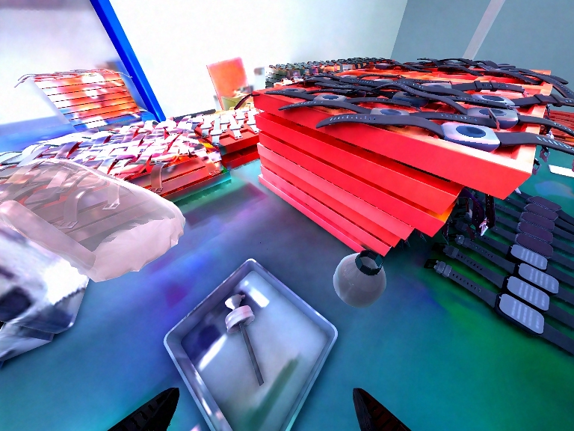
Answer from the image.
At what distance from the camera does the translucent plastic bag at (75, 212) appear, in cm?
22.1 centimeters.
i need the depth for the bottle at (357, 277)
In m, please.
0.213 meters.
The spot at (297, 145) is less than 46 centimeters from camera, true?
Yes.
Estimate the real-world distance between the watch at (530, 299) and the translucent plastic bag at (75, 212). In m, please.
0.624 meters.
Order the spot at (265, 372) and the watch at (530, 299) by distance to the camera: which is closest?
The spot at (265, 372).
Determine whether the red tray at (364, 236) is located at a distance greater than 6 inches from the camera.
Yes.
